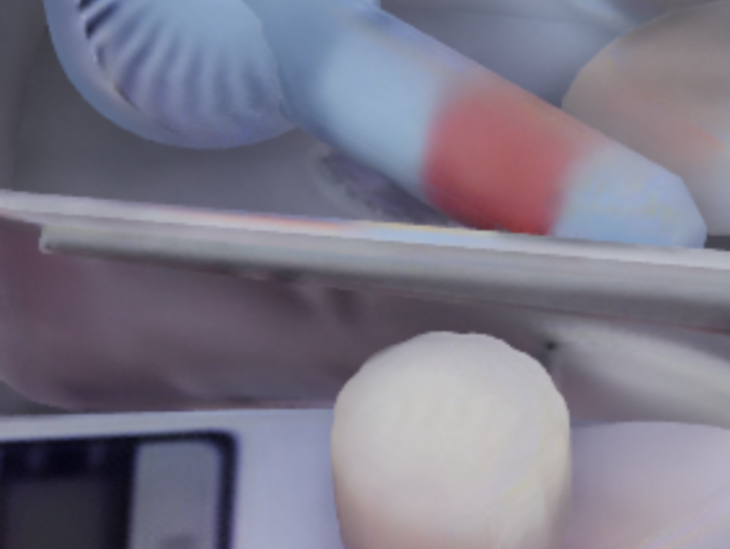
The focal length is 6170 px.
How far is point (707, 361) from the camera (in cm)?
108.9
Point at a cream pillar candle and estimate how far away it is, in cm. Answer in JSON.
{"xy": [441, 436], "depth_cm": 104.6}
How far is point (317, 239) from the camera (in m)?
1.068
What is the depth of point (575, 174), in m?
1.105
